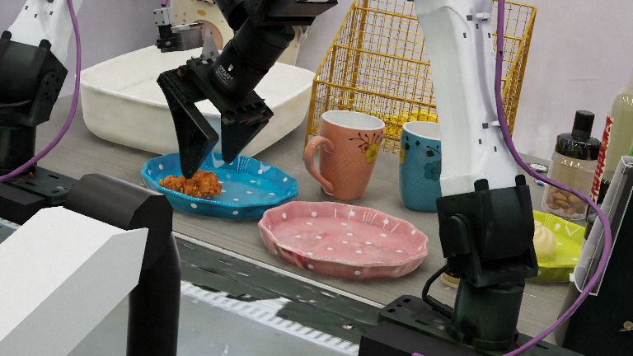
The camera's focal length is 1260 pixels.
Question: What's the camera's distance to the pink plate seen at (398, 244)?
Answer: 1.5 m.

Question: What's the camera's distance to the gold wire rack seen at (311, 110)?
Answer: 1.7 m.

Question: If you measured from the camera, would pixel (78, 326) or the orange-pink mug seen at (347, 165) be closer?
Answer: Pixel (78, 326).

